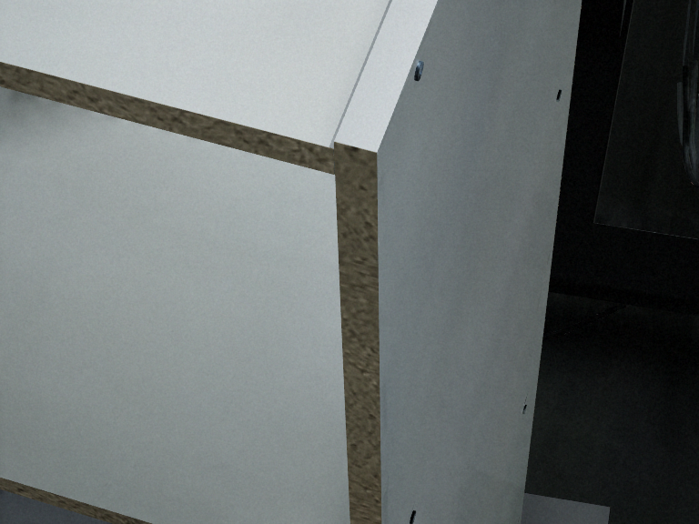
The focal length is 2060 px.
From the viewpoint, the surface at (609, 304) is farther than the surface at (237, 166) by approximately 123.1 centimetres.
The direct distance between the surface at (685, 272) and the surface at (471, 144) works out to 133.7 centimetres.
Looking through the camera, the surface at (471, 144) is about 72.1 centimetres away.
